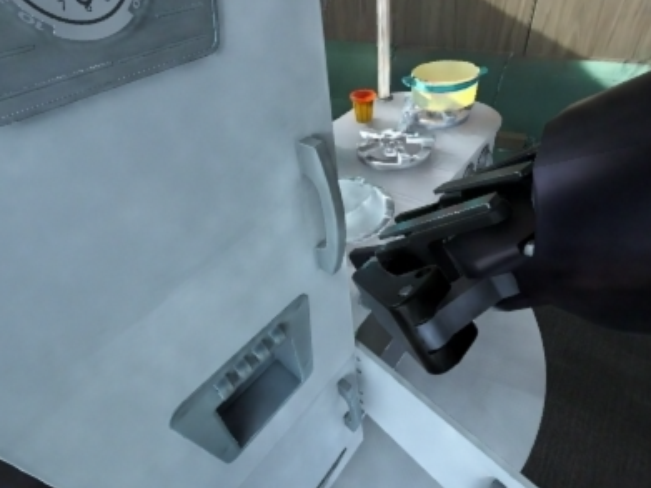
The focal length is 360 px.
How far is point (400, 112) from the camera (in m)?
0.767
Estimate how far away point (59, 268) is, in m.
0.158
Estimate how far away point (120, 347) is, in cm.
19.5
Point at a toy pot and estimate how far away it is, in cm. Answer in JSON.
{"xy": [428, 90], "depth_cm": 66.5}
